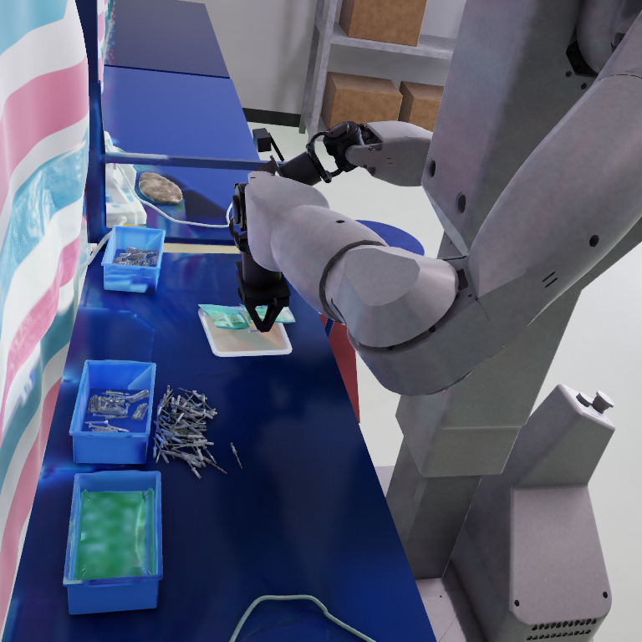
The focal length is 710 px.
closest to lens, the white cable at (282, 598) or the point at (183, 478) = The white cable at (282, 598).
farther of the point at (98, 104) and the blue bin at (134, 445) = The point at (98, 104).
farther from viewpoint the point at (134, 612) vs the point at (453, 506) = The point at (453, 506).
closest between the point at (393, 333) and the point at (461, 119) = The point at (393, 333).
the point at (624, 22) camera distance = 75.2 cm.
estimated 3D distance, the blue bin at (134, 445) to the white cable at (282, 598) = 26.9 cm.
